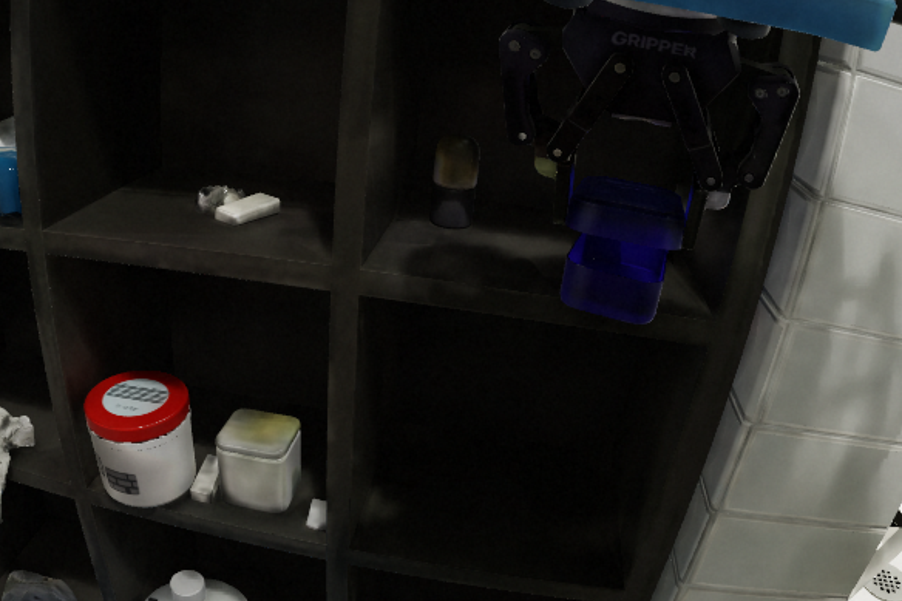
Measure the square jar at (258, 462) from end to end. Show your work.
Physical span ≈ 8.8 cm
Endpoints: (258, 411), (258, 511)
Span in pixels = 511 - 411 = 100 px
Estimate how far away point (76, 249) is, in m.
0.48
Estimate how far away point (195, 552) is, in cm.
87.9
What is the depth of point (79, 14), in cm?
45.5
